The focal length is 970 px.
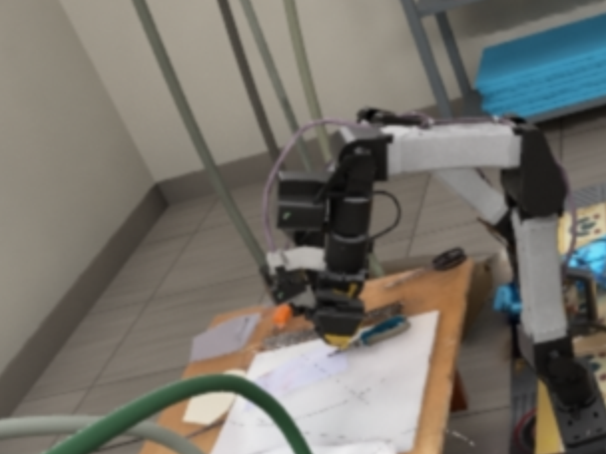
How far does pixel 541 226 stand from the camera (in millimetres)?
1295

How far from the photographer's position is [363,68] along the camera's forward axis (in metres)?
3.534

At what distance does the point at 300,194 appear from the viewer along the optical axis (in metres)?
1.243

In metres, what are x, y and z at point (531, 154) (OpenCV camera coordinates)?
(0.296, -0.095, 1.242)

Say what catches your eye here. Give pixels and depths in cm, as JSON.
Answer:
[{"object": "white paper", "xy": [290, 379], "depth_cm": 185.7}]

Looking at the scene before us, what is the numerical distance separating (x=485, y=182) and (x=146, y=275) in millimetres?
1911

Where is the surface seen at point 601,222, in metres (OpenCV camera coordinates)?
(0.785, -0.016, 2.497)

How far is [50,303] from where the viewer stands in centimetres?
321.2

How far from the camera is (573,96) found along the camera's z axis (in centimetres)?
297.7

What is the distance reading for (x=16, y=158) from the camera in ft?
10.665

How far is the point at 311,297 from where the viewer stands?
5.837 feet

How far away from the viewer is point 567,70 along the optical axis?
9.629 feet
